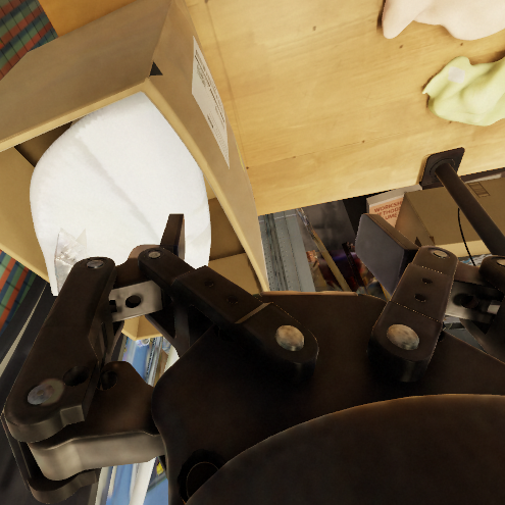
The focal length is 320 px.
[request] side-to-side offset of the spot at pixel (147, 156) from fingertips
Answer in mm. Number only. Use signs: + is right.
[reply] -89
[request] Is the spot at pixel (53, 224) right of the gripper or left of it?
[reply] left
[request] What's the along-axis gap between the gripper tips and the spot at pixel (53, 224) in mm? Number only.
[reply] 160
